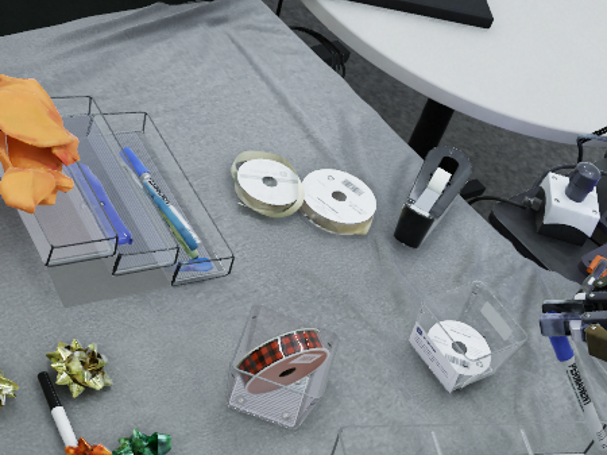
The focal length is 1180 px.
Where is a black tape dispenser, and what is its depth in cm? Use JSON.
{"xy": [410, 230], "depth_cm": 149.4}
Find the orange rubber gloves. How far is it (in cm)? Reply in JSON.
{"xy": [42, 124], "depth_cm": 124.9}
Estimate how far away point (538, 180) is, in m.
1.793
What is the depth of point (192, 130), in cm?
152.2
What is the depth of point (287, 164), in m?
1.511
